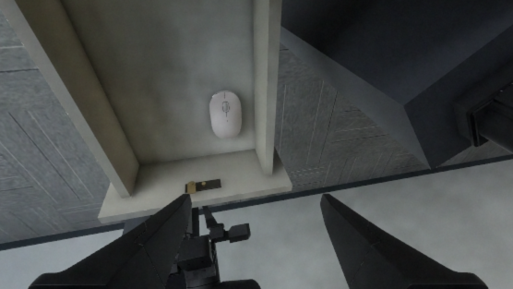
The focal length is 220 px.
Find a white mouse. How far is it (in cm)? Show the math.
Pixel: (231, 109)
Endpoints: (225, 90), (225, 138)
Size in pixels = 138 - 90 = 48 px
Actual size ≈ 9.0 cm
Depth = focal length * actual size / size in pixels = 220 * 9.0 / 48 = 41.2 cm
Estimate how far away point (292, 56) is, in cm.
89.5
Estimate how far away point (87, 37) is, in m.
0.309
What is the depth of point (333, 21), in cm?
36.4
